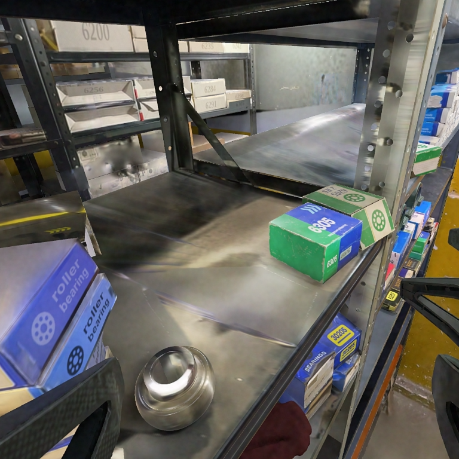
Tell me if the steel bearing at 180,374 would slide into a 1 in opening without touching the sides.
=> no
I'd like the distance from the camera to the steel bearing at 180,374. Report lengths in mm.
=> approx. 198 mm
